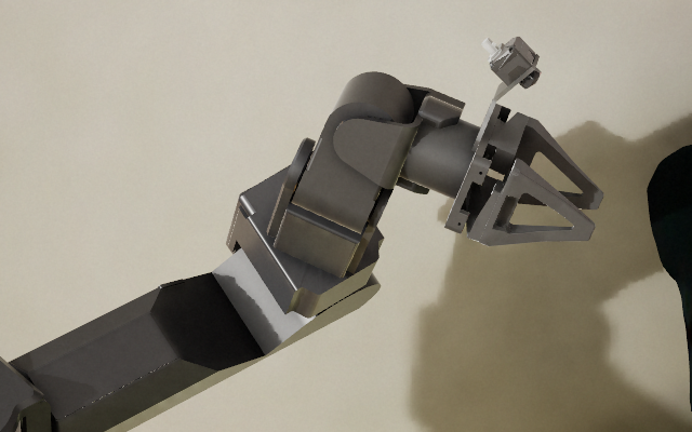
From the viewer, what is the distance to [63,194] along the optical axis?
2468mm

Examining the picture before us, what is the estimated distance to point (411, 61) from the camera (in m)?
2.346

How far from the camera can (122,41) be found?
236.1 cm

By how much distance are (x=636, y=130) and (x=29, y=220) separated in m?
0.584

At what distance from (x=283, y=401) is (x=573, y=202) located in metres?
0.707

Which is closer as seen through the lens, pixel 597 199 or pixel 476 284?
pixel 597 199

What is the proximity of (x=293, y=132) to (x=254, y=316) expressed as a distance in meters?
0.281

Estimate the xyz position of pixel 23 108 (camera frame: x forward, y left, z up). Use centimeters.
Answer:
(241.4, 29.8, 9.9)

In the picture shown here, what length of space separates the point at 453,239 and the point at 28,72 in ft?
1.398

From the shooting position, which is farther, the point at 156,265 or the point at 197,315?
the point at 156,265

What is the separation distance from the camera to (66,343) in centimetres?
205.3

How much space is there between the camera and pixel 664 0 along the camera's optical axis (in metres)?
2.287

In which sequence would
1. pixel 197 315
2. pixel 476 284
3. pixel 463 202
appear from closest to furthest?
1. pixel 463 202
2. pixel 197 315
3. pixel 476 284

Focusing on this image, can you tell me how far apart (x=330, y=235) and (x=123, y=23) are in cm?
45.1

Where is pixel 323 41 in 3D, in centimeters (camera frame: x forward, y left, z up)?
(234.2, 2.0, 15.7)

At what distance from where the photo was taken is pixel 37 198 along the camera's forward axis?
247.3cm

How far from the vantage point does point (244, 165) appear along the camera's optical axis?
95.66 inches

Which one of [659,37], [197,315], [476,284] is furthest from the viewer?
[476,284]

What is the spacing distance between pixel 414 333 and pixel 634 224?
0.248 meters

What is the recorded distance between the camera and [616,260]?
2.456m

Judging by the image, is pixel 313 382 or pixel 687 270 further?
pixel 313 382

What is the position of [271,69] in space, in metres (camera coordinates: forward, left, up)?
(2.365, 0.067, 0.133)

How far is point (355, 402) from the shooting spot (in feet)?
8.484
